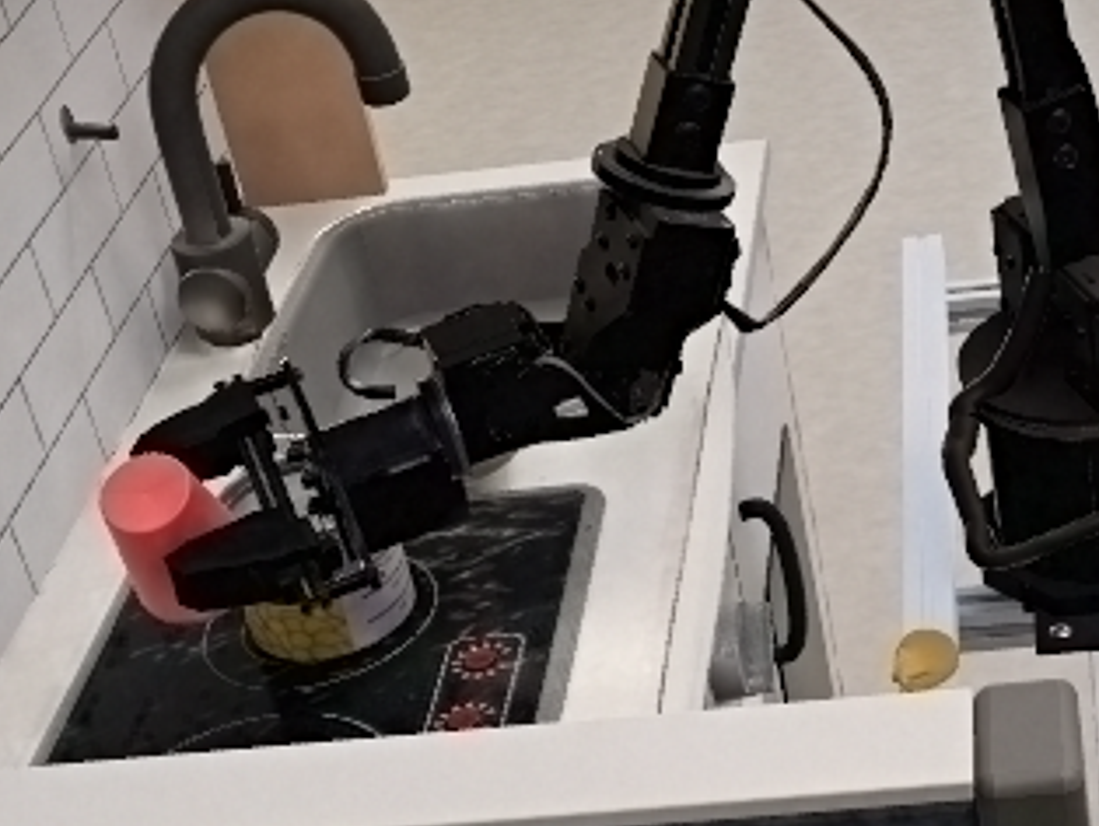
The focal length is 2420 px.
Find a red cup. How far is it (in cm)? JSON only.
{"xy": [134, 498], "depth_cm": 79.7}
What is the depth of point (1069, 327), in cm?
88.5
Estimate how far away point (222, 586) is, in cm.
81.4
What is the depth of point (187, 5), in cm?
105.7
